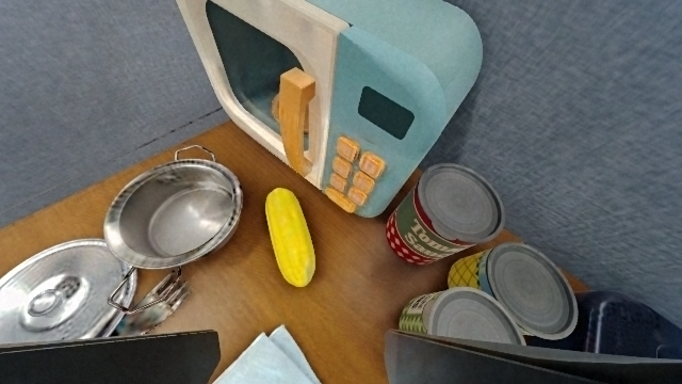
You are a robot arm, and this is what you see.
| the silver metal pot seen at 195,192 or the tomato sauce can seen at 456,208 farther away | silver metal pot |
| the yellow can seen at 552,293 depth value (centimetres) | 15.2 |
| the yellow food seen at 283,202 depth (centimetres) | 18.6 |
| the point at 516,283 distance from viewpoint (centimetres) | 15.3 |
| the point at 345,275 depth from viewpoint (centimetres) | 18.9 |
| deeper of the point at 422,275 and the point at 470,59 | point at 422,275 |
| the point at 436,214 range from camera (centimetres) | 14.3 |
